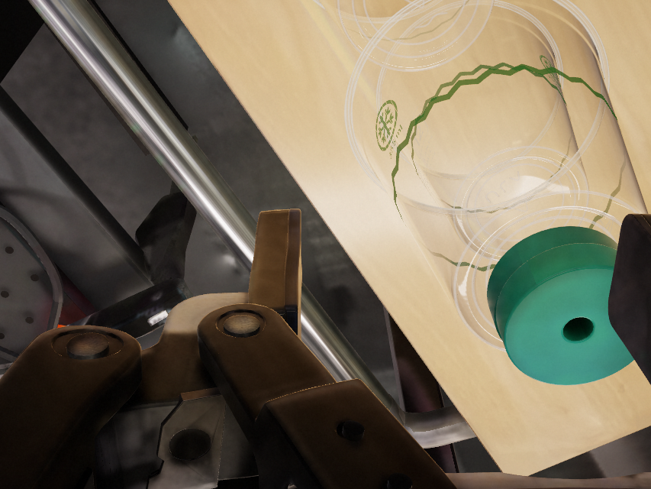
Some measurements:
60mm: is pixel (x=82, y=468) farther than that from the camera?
Yes.
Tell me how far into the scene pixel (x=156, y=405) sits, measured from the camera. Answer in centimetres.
10.5cm.
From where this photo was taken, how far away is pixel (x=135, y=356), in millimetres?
103mm.
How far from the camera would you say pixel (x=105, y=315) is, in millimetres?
584mm.
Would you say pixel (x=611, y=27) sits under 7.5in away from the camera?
No.
